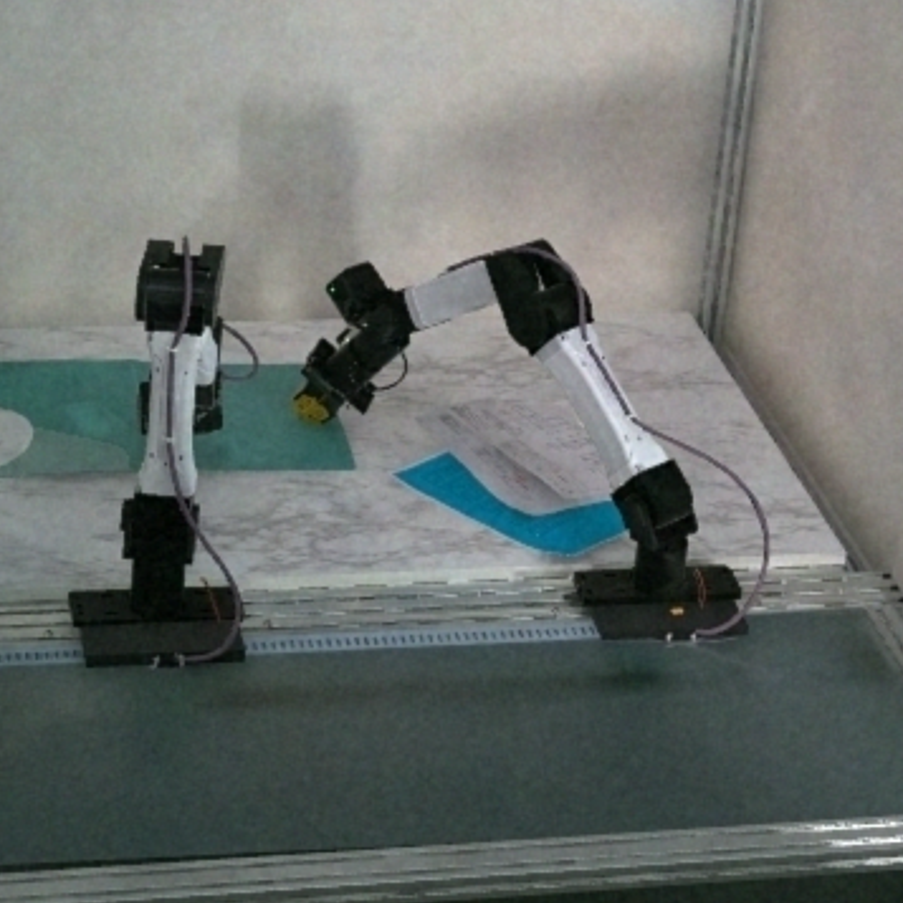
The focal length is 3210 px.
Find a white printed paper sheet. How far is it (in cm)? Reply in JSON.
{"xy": [514, 428], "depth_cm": 426.9}
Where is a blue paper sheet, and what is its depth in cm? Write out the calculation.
Position in the image: (428, 476)
Edges: (393, 470), (615, 538)
Size in pixels = √((615 - 393)² + (538 - 470)²) = 232 px
Physical size ≈ 31.2 cm
Distance from the camera = focal length · physical size / size in pixels = 3210 · 31.2 / 232 = 431.7 cm
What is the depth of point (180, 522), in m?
3.681
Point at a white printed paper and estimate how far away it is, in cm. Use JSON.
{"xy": [509, 489], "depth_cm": 411.1}
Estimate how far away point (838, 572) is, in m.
4.008
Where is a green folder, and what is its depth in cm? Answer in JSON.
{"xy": [69, 421], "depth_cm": 416.3}
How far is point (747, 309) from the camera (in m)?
4.568
